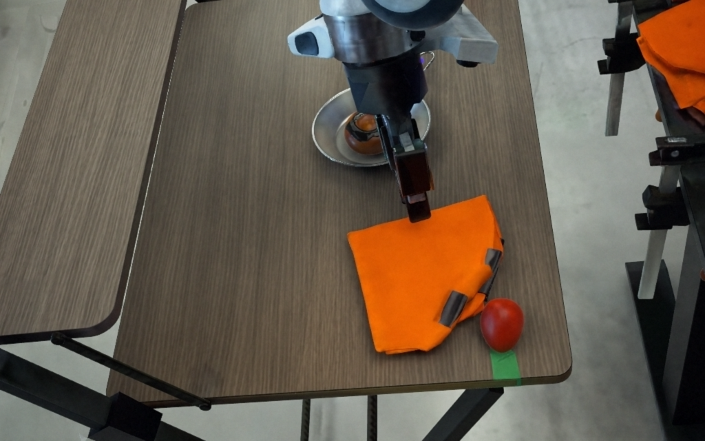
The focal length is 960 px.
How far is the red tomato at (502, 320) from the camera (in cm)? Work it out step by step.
Real span ≈ 5.0 cm
Endpoints: (502, 298), (502, 352)
Span in the image = 352 − 298 = 54 px
Depth = focal length × real span / span in the image = 960 × 5.0 / 54 = 88.9 cm
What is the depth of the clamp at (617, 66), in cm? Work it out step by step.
Real span ≈ 5.5 cm
Endpoints: (598, 69), (644, 64)
Span in the image = √((644 − 598)² + (69 − 64)²) = 46 px
Depth = focal length × real span / span in the image = 960 × 5.5 / 46 = 114.8 cm
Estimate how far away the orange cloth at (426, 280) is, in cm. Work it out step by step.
Real span ≈ 14.0 cm
Endpoints: (364, 298), (501, 260)
Span in the image = √((501 − 364)² + (298 − 260)²) = 142 px
Depth = focal length × real span / span in the image = 960 × 14.0 / 142 = 94.6 cm
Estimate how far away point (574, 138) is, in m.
2.027
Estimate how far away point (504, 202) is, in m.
1.020
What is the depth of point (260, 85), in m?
1.204
